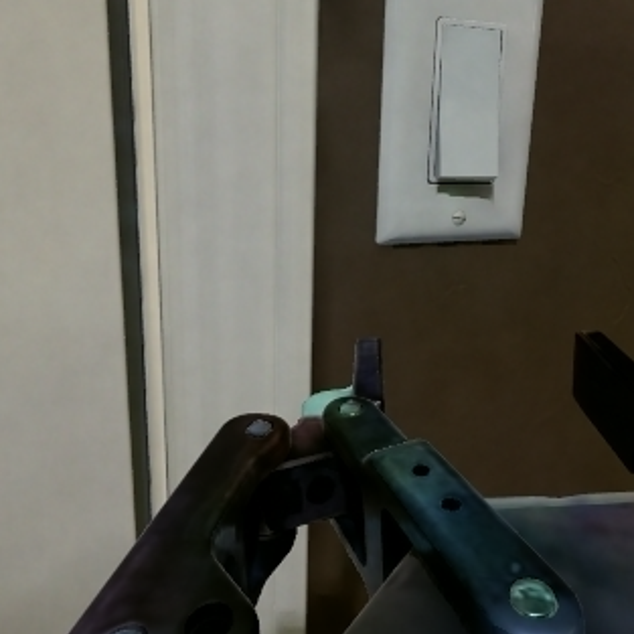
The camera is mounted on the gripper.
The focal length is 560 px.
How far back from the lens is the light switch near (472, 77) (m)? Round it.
Estimated at 0.23 m.
